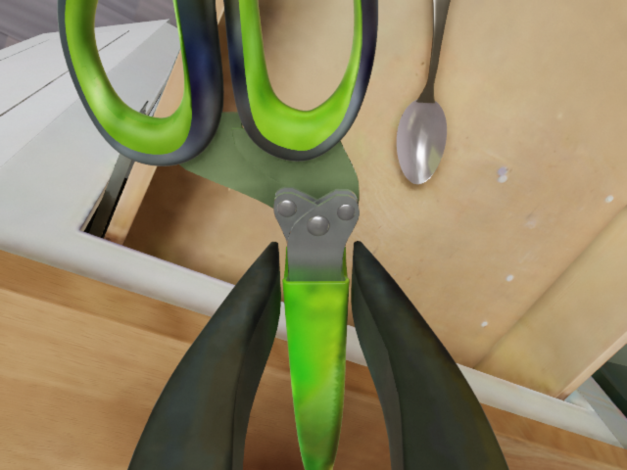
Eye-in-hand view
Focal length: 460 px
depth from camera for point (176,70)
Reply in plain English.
From the lens, point (176,70) is about 250 mm away.
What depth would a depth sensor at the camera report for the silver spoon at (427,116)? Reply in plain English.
The distance between the camera and the silver spoon at (427,116) comes out to 382 mm.
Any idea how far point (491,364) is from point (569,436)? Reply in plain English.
Measured in 3D, the distance from point (491,364) to point (569,436) is 194 mm.
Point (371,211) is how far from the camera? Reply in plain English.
The depth of point (371,211) is 427 mm.
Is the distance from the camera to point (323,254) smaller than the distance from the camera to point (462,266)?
yes
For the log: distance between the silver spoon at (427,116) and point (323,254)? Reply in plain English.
The Euclidean distance from the silver spoon at (427,116) to point (323,254) measures 283 mm.
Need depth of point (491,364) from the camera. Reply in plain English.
In this image, the depth of point (491,364) is roughly 534 mm.
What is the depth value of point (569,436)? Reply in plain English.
Relative to the camera, point (569,436) sits at a depth of 341 mm.
